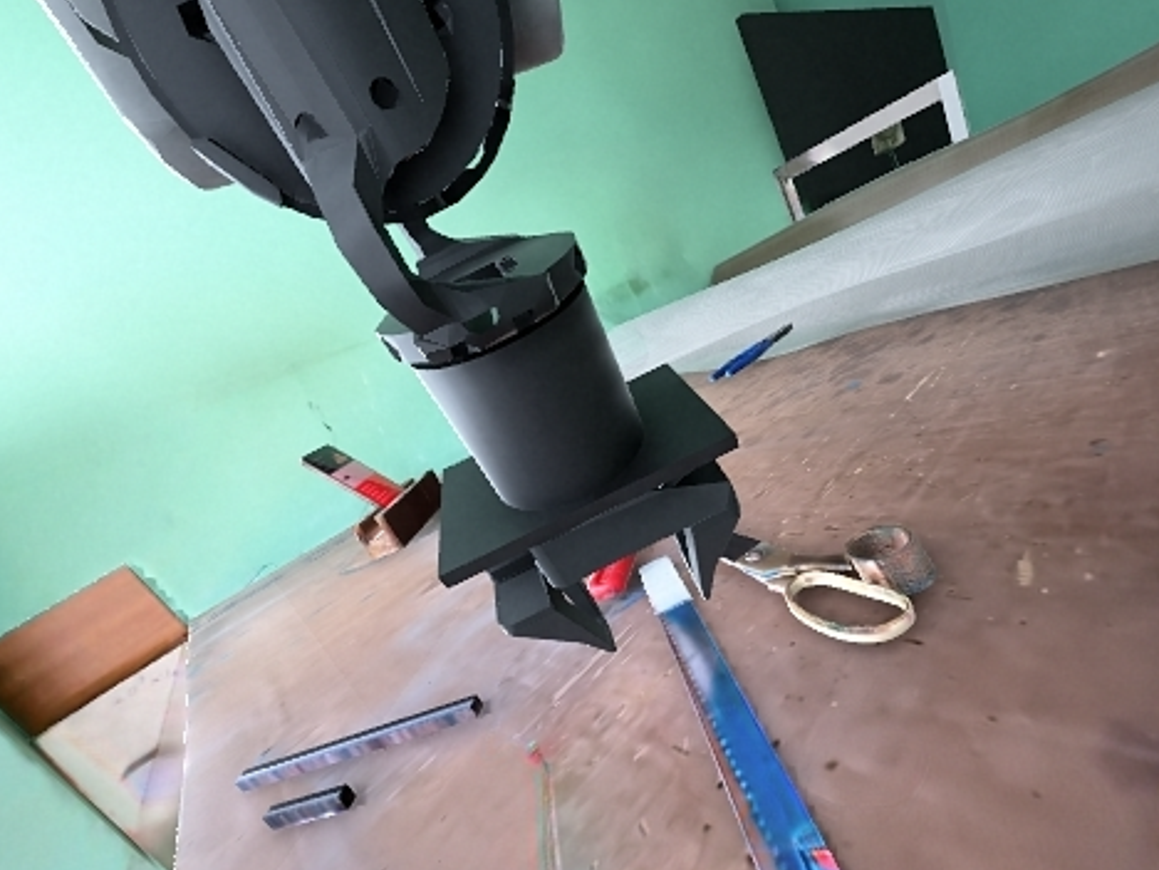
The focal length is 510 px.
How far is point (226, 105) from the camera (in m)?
0.092
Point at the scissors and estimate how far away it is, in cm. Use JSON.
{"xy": [902, 573], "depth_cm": 26.4}
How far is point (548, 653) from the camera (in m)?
0.360
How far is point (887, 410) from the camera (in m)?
0.472
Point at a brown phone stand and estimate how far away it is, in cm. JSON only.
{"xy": [375, 536], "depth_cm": 76.5}
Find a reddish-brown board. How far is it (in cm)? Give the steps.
Pixel: (43, 672)
Endpoints: (47, 610), (100, 696)
Size in pixels = sqrt((100 - 47)^2 + (696 - 610)^2) = 101 px
True size: about 15.9 cm
Distance from the camera = focal length * true size / size in pixels = 510 * 15.9 / 101 = 80.3 cm
